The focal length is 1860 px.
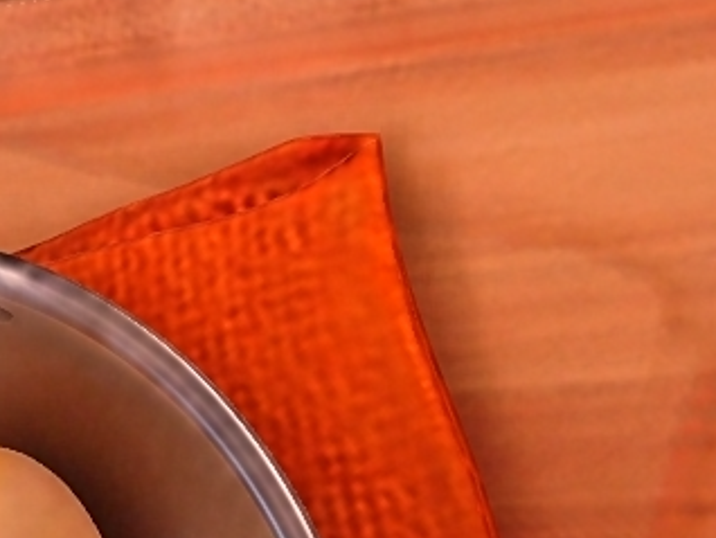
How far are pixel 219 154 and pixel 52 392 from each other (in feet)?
0.102

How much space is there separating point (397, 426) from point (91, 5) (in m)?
0.058

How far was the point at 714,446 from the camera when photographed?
0.179 metres

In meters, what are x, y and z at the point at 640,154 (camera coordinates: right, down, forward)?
(0.027, -0.011, 0.182)

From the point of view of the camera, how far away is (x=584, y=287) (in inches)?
7.20

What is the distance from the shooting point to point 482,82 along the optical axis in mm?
186

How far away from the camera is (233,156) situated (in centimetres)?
19.4

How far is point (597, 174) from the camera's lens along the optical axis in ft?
0.600

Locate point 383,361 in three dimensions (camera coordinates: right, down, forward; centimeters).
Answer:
(0.2, 0.9, 18.1)

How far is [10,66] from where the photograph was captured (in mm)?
201

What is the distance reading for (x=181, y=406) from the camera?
157 millimetres

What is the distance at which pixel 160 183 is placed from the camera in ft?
0.643

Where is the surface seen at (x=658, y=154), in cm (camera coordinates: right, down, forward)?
(2.9, -1.1, 18.1)

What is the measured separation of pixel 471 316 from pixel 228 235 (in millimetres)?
26

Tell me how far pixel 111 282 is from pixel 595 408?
51 millimetres

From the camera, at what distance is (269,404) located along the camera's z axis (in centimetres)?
18.4
